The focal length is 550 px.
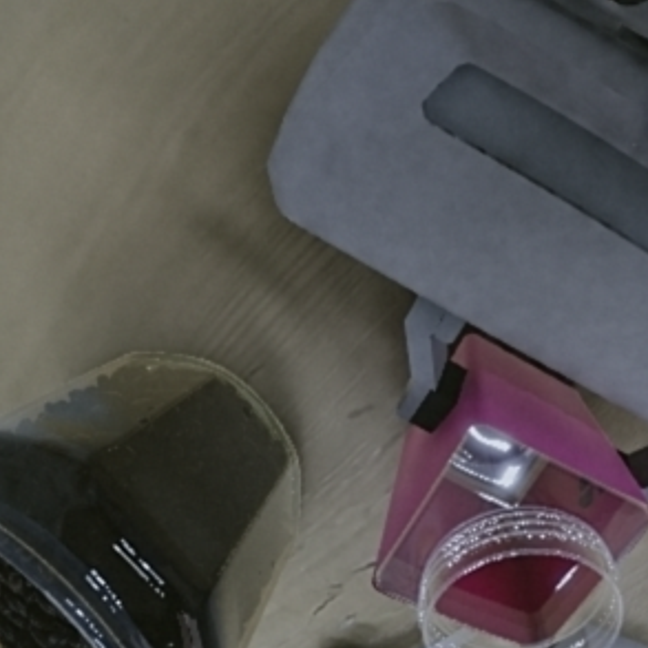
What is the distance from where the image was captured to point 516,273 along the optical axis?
11.6cm

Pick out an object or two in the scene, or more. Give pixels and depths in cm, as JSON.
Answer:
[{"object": "glass jar", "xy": [131, 492], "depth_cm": 14.1}, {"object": "pink container", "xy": [505, 485], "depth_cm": 11.2}]

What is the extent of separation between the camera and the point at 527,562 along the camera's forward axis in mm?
173

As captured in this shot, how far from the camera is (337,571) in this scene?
0.835 ft

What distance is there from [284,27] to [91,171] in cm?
11.2

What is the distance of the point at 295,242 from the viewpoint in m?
0.227

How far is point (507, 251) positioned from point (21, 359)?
26.7 centimetres

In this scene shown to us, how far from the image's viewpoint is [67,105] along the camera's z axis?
0.243 metres

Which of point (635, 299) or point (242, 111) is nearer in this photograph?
point (635, 299)

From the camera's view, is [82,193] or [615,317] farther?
[82,193]

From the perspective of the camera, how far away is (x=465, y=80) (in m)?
0.103

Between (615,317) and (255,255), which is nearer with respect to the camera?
(615,317)

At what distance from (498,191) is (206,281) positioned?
0.158 meters

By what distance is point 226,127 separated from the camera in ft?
0.738

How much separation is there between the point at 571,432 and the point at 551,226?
0.218 ft

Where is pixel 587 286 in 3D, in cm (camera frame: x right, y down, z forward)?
(5.7, -0.8, 11.1)

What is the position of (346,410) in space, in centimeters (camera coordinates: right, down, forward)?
(0.9, 3.7, 23.6)

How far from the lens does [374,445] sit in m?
0.236
